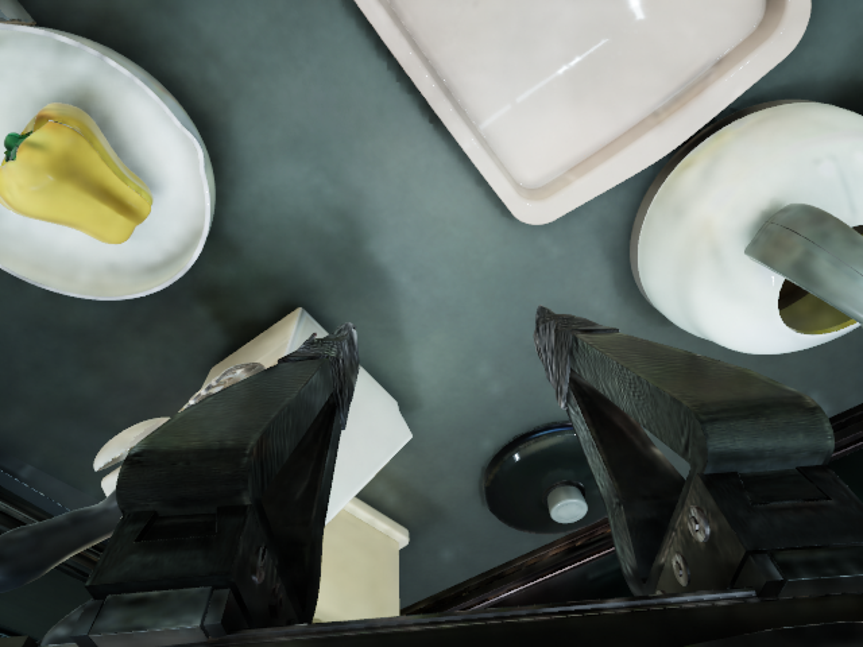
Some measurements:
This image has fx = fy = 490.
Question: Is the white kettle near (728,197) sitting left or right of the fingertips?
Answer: right

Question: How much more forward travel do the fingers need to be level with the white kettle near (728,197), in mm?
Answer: 74 mm

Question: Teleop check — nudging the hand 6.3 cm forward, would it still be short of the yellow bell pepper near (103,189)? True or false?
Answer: true

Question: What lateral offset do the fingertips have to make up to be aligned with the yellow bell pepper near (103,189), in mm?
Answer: left by 137 mm

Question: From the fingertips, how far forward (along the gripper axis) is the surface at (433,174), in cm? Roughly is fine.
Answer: 12 cm

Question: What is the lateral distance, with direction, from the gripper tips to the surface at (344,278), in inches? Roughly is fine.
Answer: left by 2 in

